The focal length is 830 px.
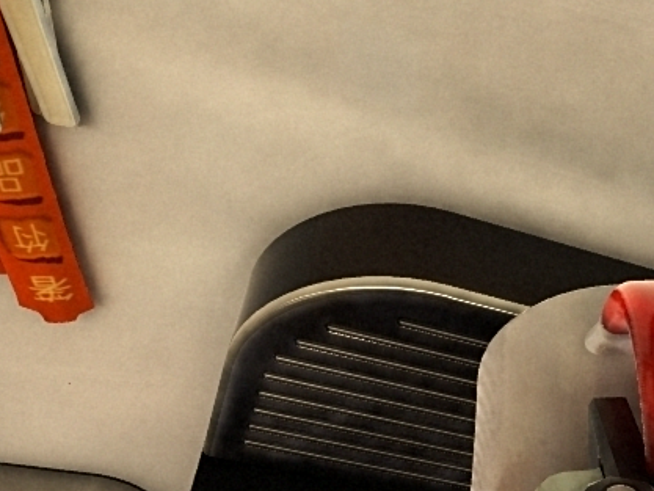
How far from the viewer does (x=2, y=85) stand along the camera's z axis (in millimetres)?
268

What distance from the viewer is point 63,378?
0.383m

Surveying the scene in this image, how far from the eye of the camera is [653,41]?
22.8cm

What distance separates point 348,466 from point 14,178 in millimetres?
157

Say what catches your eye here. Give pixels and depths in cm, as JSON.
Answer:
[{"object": "disposable knife", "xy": [50, 87], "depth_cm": 26.6}]

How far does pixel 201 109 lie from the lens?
0.271m

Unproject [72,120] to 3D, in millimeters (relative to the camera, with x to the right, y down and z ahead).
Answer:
(-75, -38, 272)

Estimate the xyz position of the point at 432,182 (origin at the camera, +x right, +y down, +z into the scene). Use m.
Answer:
(0.036, -0.021, 0.278)

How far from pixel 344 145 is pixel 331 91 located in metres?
0.020

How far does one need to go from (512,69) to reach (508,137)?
2.5 cm

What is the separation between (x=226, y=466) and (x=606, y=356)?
0.623 feet

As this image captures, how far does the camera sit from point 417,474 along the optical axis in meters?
0.329

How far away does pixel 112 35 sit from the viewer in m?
0.258

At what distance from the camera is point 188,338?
35.2 cm

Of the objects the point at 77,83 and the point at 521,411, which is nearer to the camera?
the point at 521,411

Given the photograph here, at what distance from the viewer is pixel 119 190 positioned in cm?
30.1
